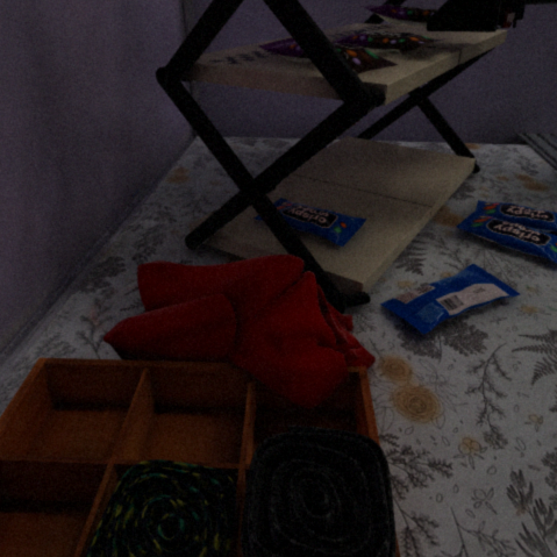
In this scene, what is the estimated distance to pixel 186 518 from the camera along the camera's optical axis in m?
0.287

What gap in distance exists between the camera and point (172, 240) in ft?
2.145

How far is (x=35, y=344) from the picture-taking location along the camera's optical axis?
47.7cm

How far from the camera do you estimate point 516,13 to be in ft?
1.684

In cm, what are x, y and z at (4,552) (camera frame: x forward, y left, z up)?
(30.9, 17.5, -17.2)

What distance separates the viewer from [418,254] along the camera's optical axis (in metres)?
0.622

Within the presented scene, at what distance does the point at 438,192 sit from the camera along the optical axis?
71.2 cm

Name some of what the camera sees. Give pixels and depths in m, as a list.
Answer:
- black rolled tie (315, 470): 0.268 m
- blue candy bag (447, 304): 0.498 m
- red cloth (204, 318): 0.379 m

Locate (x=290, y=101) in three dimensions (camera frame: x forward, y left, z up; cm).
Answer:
(106.5, -2.5, 41.0)

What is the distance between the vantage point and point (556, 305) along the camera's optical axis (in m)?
0.531

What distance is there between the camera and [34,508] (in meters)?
0.333

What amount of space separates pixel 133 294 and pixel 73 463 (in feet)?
0.843
